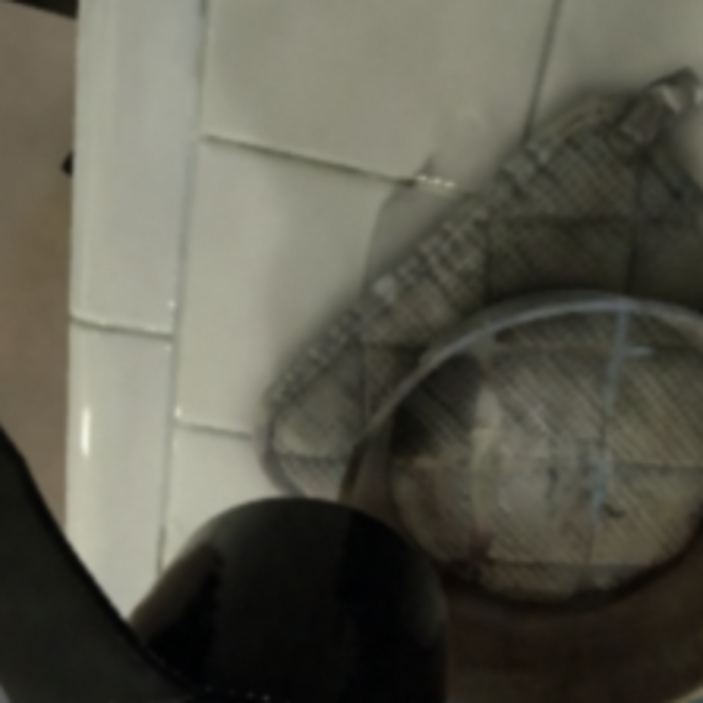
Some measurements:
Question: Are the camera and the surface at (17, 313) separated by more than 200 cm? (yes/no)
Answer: No.

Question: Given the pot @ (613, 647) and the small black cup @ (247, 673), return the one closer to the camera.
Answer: The small black cup.

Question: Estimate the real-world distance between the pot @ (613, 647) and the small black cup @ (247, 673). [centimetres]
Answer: 19.0 cm.

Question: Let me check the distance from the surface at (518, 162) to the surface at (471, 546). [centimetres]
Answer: 15.5 cm.

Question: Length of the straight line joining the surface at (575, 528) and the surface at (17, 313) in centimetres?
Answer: 125.4 cm.

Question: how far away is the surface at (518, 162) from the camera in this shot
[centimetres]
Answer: 21.3 cm.

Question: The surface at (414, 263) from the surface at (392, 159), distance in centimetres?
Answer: 3.7 cm.

